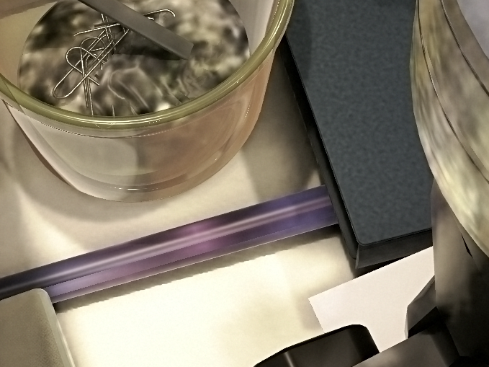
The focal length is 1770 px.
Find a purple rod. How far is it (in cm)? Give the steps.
Position in the image: (266, 229)
Edge pixels: (160, 231), (171, 269)
Size in the image = √((171 − 160)² + (269 − 231)²) = 40 px
Real size ≈ 1.0 cm
Depth = focal length × real size / size in the image = 1770 × 1.0 / 40 = 44.2 cm
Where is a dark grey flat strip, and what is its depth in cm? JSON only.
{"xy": [157, 37], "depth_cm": 46.5}
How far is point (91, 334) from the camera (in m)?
0.464
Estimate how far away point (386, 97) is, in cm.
45.7
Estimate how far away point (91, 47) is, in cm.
47.4
